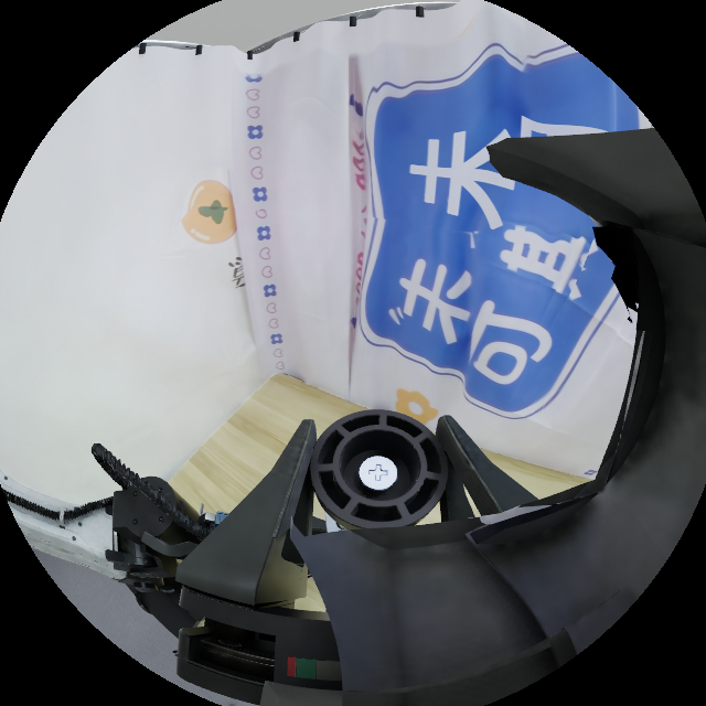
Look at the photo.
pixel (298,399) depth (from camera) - 64.2 centimeters
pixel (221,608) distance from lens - 3.0 centimeters
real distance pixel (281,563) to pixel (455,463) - 6.8 centimeters
